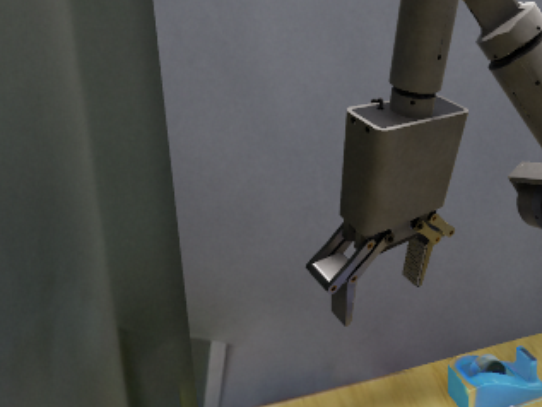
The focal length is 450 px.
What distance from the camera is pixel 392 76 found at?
0.303 m

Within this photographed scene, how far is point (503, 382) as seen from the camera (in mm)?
453

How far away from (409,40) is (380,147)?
0.249ft

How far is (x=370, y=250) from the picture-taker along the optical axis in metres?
0.359

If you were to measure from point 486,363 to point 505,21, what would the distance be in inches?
14.56

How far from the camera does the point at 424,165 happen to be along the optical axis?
0.330 metres

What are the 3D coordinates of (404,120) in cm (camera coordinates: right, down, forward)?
(10.0, -6.0, 30.4)

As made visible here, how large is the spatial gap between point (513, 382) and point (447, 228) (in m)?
0.207

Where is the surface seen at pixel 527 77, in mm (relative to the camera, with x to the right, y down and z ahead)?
(189, -92, 283)

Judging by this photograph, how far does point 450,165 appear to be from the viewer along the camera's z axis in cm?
34.7

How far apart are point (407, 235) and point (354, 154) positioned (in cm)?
10.7

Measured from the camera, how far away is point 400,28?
0.925 ft

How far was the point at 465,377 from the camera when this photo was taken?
0.468 m

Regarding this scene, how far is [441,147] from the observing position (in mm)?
329
